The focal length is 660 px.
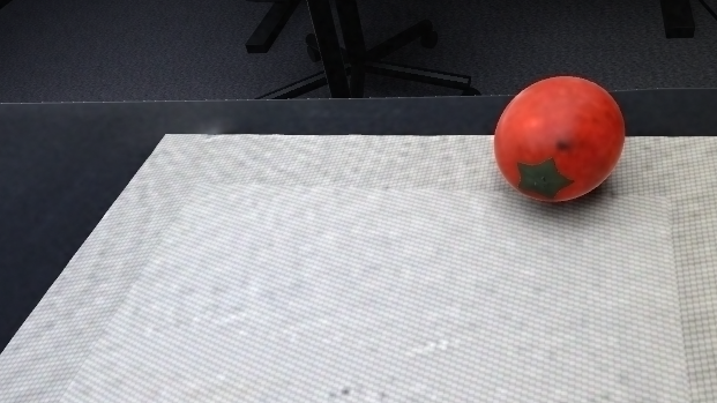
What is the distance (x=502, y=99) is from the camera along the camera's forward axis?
359mm

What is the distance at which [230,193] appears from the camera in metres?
0.340

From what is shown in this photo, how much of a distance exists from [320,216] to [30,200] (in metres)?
0.174

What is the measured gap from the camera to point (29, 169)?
39.6 centimetres

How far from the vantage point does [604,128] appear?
0.260m

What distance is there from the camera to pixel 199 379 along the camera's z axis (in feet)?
0.846

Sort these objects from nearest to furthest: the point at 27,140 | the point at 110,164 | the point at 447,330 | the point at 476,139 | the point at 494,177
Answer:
the point at 447,330, the point at 494,177, the point at 476,139, the point at 110,164, the point at 27,140

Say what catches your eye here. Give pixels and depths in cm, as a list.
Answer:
- red tomato (543, 139): 25.9 cm

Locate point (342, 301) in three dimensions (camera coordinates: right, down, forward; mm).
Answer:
(-7, 41, 273)

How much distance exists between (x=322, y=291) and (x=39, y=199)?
7.49 inches

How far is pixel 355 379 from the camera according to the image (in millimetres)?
244

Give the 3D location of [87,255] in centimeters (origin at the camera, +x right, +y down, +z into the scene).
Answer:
(-13.2, 2.6, 32.5)

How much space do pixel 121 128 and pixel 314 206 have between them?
0.161m

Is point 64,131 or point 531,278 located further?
point 64,131

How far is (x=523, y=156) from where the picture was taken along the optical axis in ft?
0.866

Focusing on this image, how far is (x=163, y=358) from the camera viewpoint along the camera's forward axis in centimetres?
26.9

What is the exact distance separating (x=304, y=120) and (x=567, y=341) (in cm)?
20.2

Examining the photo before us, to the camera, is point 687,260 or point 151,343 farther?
point 151,343
